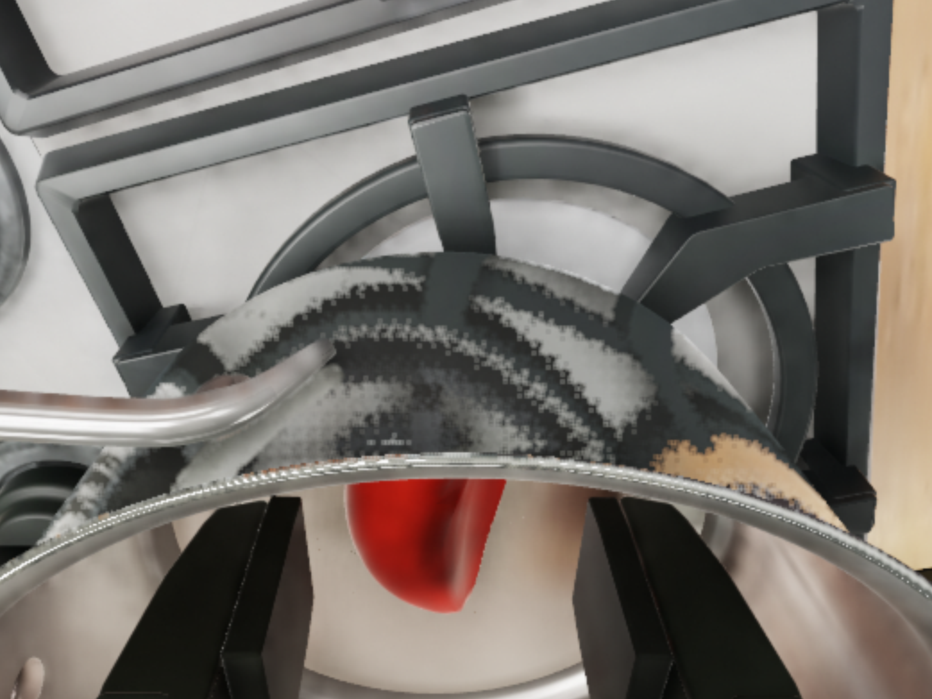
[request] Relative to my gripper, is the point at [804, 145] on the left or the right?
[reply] right
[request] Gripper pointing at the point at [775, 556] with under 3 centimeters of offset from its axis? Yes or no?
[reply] no
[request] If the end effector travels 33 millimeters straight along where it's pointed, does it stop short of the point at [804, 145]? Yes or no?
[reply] yes
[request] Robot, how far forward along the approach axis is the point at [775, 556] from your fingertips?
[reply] 7 millimeters
